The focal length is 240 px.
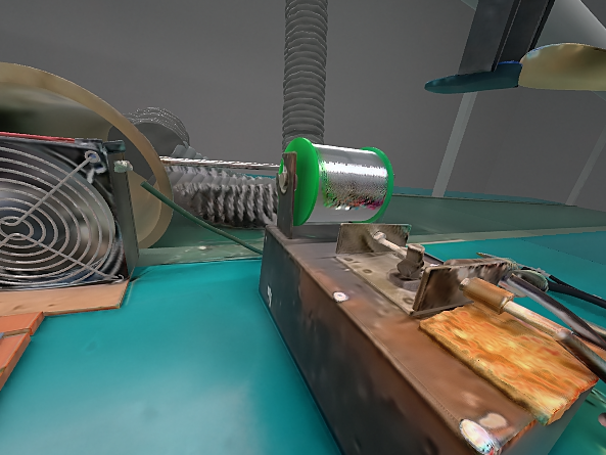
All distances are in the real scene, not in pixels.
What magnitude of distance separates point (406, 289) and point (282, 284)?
0.273 feet

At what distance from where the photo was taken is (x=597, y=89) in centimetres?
14.4

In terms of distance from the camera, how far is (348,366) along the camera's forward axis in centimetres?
10.4

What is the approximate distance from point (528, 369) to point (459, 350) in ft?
0.07

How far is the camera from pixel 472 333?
0.09m

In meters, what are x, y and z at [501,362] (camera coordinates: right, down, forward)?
(0.067, 0.045, 0.080)

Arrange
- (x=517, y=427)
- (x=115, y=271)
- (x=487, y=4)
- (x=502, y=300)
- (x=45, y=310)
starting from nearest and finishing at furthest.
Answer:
(x=517, y=427)
(x=502, y=300)
(x=487, y=4)
(x=45, y=310)
(x=115, y=271)

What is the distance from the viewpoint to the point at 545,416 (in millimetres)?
66

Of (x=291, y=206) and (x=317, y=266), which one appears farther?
(x=291, y=206)

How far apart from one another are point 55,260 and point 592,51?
0.38m

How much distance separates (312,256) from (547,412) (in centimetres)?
11.3

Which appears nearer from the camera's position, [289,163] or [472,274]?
[472,274]

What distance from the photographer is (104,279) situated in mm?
203

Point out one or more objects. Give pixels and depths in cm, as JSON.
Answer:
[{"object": "wooden fixture", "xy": [11, 343], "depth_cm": 13.1}]

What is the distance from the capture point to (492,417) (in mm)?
66

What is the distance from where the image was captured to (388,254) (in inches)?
6.78

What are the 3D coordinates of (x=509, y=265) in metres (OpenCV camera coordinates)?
(0.122, 0.022, 0.142)

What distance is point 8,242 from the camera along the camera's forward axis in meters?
0.17
